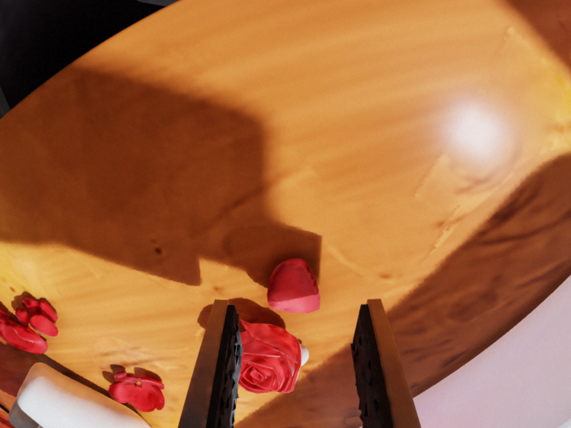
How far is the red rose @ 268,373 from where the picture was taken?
The camera sees the red rose @ 268,373 at a depth of 11.3 centimeters.

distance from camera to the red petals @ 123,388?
The red petals @ 123,388 is at a depth of 16.5 centimeters.

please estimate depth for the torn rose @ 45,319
The torn rose @ 45,319 sits 13.0 centimeters from the camera.

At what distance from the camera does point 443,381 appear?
The distance from the camera to point 443,381 is 15.9 centimeters.

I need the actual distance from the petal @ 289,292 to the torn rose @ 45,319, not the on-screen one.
Between the petal @ 289,292 and the torn rose @ 45,319, the distance is 12.5 centimeters.

